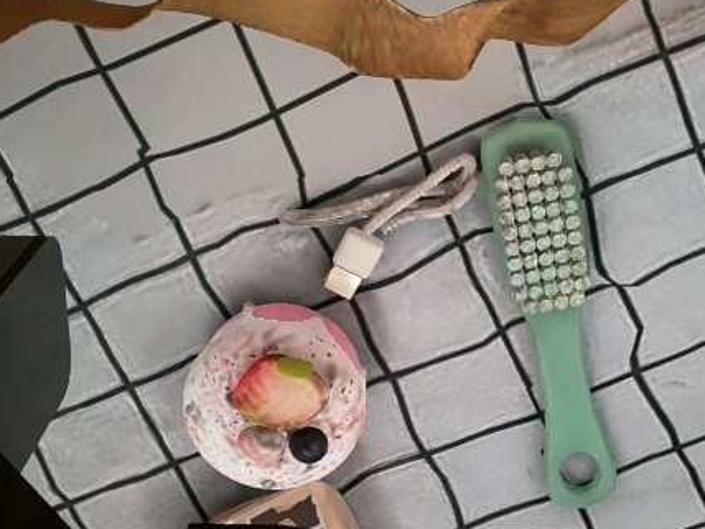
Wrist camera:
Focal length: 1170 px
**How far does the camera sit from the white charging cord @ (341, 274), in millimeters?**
441mm

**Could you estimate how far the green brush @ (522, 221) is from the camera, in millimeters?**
422mm

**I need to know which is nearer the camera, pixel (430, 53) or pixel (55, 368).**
pixel (55, 368)

